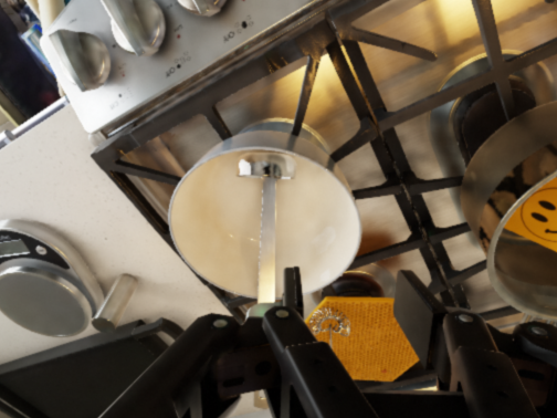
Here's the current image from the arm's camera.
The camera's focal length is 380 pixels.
Between the spot at pixel [0, 163] and the dark oven mitt at [3, 46], the one closer to the camera is the spot at pixel [0, 163].
Between the silver kitchen scale at [11, 261] and the spot at pixel [547, 73], the one closer to the camera is the spot at pixel [547, 73].
Between the spot at pixel [431, 169] and the spot at pixel [526, 54], the one closer to the camera is the spot at pixel [526, 54].
Between the range knob at [79, 49] and the spot at pixel [41, 298], the one closer to the camera is the range knob at [79, 49].
Between the spot at pixel [55, 86] and the silver utensil at [249, 166], the one closer to the camera is the silver utensil at [249, 166].
The distance from the camera to the spot at pixel [39, 279] is 0.52 m.
